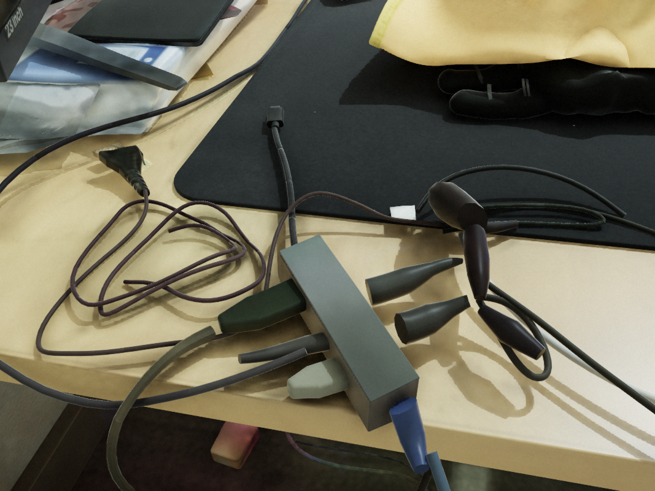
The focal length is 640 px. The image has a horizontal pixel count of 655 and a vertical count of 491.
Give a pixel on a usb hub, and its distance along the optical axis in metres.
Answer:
[336,297], 0.318 metres

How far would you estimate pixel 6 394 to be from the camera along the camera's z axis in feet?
3.170

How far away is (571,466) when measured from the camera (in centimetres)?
28.0

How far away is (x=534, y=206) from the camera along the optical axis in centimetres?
38.4

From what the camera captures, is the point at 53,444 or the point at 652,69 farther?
the point at 53,444

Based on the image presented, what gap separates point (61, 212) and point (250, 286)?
16.3cm

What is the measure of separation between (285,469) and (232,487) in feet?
0.301

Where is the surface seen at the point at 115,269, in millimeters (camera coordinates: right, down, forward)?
(-121, 14, 370)

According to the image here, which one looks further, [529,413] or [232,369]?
[232,369]

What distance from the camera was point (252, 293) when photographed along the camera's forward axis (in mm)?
358

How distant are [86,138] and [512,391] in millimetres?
371

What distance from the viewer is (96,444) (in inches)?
45.76

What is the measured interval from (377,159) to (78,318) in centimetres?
21.7

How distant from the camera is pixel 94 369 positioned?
0.325 metres

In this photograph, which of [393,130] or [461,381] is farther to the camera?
[393,130]

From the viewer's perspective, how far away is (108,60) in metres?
0.472

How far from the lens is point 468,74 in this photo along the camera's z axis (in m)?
0.491

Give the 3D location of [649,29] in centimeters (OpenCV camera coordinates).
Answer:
(22.3, -15.0, 44.1)
